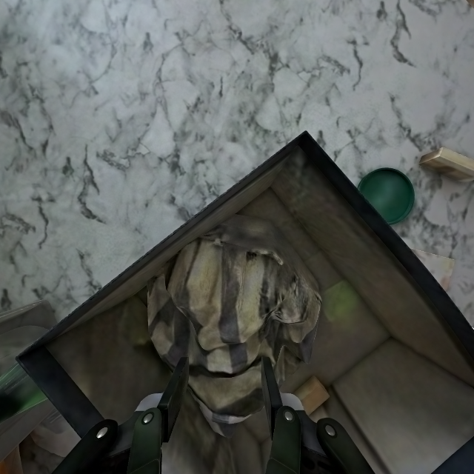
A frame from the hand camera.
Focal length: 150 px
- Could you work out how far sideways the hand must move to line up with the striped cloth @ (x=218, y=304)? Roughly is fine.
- left: 1cm
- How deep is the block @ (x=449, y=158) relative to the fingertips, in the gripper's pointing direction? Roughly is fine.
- 8cm
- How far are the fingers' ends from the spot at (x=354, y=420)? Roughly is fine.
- 21cm
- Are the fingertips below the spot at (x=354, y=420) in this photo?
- no
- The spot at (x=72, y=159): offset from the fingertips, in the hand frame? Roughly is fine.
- left: 24cm, up: 22cm and forward: 10cm
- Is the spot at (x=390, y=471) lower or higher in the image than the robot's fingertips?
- lower
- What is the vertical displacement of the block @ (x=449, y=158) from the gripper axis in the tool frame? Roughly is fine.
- up: 22cm
